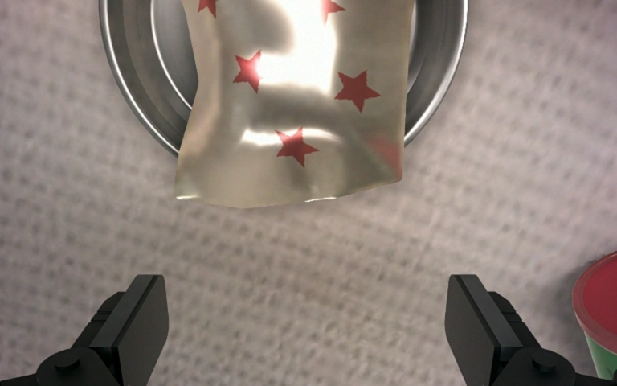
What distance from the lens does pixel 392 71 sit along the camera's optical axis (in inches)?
7.24

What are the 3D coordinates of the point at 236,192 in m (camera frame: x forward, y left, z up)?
(0.197, 0.028, 0.000)

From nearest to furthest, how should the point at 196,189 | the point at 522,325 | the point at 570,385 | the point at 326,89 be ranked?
the point at 570,385
the point at 522,325
the point at 326,89
the point at 196,189

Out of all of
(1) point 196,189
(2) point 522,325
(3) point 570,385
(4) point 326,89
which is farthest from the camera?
(1) point 196,189

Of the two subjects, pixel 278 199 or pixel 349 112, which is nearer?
pixel 349 112

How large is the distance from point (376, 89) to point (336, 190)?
0.144 ft

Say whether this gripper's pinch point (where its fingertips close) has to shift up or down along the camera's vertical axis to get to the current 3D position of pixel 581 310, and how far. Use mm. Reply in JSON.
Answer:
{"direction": "down", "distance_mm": 20}

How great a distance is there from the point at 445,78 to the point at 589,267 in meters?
0.119

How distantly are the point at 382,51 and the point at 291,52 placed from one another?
3.4 centimetres

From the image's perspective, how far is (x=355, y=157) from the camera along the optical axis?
189 millimetres

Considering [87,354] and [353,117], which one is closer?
[87,354]

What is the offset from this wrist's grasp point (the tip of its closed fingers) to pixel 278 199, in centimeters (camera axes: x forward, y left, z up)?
(4.4, 1.2, 2.9)

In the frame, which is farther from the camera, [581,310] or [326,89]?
[581,310]

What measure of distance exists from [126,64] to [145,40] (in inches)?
0.53

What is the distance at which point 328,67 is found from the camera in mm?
170

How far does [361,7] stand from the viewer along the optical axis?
0.169m

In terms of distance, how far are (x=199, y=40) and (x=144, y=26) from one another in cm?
3.5

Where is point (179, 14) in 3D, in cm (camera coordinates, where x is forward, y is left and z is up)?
(20.4, 5.3, 7.3)

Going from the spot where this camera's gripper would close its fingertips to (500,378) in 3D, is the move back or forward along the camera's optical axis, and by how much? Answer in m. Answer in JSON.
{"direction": "back", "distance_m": 0.056}

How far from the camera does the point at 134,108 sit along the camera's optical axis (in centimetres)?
20.2

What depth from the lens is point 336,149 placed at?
184 millimetres

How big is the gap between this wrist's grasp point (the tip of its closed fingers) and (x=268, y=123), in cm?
5.9

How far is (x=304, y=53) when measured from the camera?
16.7 centimetres

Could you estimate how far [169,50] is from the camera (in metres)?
0.208

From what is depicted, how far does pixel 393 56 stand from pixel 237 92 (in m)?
0.059

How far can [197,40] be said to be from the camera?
7.30 inches

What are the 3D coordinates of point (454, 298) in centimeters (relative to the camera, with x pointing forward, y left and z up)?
(14.4, -4.2, -3.0)
